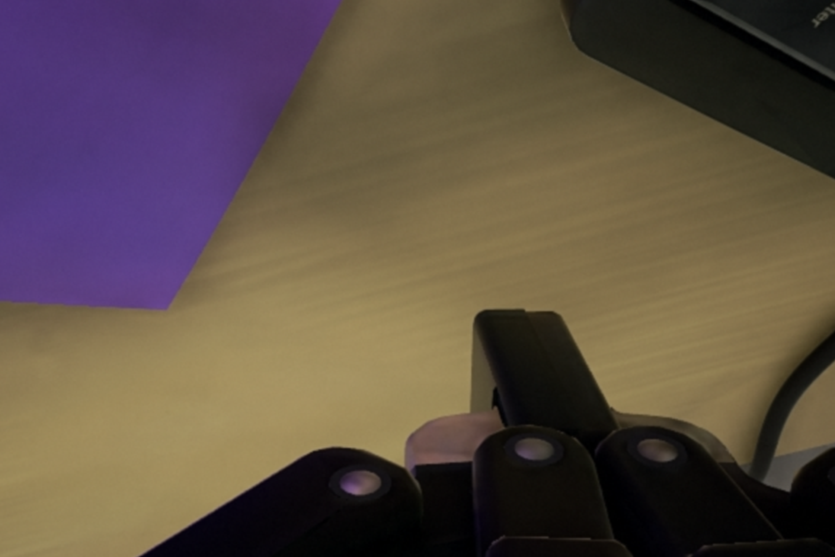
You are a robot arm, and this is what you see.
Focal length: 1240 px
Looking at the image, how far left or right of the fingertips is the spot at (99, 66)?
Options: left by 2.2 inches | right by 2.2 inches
left by 2.2 inches
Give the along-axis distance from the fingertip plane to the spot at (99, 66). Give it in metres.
0.013 metres.
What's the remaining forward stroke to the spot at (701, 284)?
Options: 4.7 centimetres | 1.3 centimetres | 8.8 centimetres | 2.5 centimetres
8.8 centimetres
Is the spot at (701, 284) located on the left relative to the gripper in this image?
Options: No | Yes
No
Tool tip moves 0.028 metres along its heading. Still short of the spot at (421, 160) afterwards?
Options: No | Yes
Yes
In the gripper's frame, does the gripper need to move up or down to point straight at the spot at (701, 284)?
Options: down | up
down
